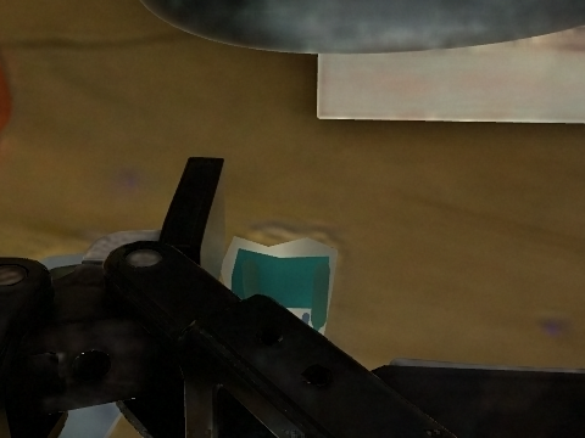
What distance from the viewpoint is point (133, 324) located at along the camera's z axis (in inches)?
4.42

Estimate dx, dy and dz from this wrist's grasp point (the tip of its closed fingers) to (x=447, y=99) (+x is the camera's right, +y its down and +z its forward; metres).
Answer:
(0.010, -0.023, 0.029)

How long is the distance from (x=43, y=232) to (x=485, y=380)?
162 mm

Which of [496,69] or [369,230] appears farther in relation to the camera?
[369,230]

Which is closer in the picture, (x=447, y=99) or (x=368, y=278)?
(x=447, y=99)

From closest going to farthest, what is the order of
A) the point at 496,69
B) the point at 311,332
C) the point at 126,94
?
1. the point at 311,332
2. the point at 496,69
3. the point at 126,94

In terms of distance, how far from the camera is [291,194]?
0.726ft

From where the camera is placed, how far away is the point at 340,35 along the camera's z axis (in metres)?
0.151

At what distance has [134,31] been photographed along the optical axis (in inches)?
8.50

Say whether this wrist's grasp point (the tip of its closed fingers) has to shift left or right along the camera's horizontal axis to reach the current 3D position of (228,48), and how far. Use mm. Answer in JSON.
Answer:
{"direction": "left", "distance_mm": 47}

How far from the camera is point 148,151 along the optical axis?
0.221 m

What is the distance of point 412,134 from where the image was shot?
217 mm

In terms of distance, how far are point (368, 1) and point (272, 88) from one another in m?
0.076

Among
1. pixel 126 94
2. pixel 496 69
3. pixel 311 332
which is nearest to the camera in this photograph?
pixel 311 332

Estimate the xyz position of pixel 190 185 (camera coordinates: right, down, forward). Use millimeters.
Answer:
(-18, -6, 141)

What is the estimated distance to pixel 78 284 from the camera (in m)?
0.118

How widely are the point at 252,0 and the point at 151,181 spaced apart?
8.7 cm

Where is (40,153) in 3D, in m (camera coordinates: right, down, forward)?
(-0.071, -0.018, 0.223)

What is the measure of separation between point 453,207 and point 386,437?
0.148m

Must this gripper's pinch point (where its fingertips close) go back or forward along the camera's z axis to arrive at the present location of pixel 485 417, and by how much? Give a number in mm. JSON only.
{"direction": "back", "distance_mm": 81}

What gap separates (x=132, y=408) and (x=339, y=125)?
0.119 meters

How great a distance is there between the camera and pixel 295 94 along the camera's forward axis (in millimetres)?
217

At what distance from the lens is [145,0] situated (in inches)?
6.72

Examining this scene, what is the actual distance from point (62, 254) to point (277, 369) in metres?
0.155

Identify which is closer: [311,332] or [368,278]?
[311,332]

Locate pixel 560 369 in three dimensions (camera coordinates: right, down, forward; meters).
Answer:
(0.034, 0.019, 0.101)

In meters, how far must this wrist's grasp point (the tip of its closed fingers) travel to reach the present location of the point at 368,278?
0.059
